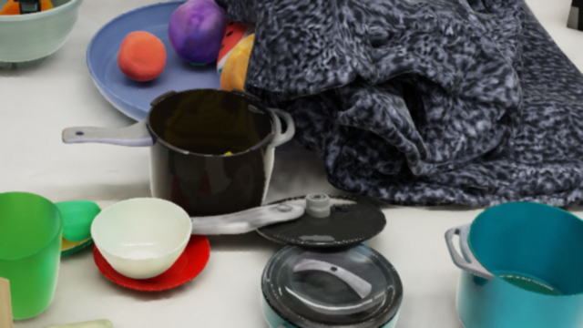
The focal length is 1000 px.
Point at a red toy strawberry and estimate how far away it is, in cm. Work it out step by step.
Pixel: (142, 66)
Opposite edges: (141, 30), (141, 81)
Size in pixels = 81 - 30 = 51 px
True size: about 5.3 cm
Depth = focal length * true size / size in pixels = 1000 * 5.3 / 51 = 103.9 cm
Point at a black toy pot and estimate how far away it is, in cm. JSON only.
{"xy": [186, 172], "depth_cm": 85.2}
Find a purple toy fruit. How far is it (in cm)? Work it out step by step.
Pixel: (187, 39)
Opposite edges: (169, 22), (223, 38)
Size in pixels = sqrt((223 - 169)^2 + (38 - 22)^2) = 56 px
True size: about 6.1 cm
Depth = focal length * true size / size in pixels = 1000 * 6.1 / 56 = 108.9 cm
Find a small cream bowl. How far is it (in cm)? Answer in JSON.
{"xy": [127, 243], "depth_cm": 85.4}
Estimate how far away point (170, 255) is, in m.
0.800
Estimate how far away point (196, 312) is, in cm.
80.8
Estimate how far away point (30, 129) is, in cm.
99.1
